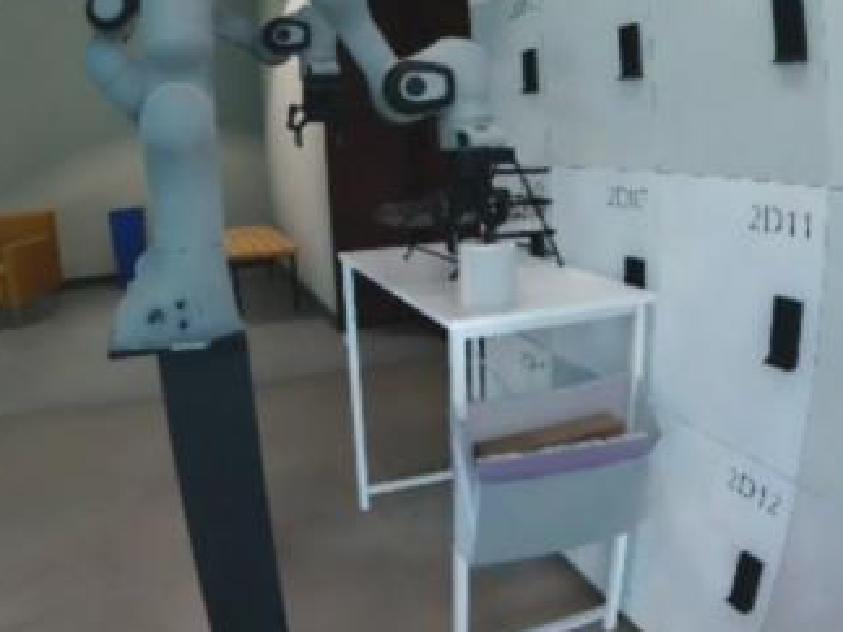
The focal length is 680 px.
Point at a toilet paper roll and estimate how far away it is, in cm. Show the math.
Pixel: (490, 271)
Edges: (486, 245), (486, 312)
Span in pixels = 312 - 245 = 67 px
Real span ≈ 10.8 cm
Distance from the camera = focal length × real span / span in pixels = 680 × 10.8 / 67 = 109.6 cm
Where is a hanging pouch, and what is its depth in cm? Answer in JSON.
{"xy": [490, 526], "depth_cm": 105.0}
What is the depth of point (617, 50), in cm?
116.3
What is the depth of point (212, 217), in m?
0.994
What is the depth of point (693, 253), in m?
1.058
